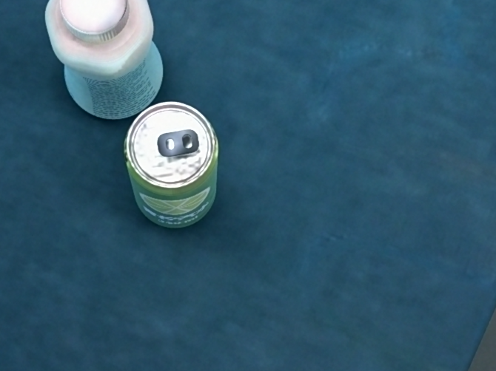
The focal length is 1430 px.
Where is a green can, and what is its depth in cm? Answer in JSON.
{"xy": [179, 159], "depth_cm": 85.3}
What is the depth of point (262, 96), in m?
1.009
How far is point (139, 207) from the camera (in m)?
0.973
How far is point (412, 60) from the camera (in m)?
1.021
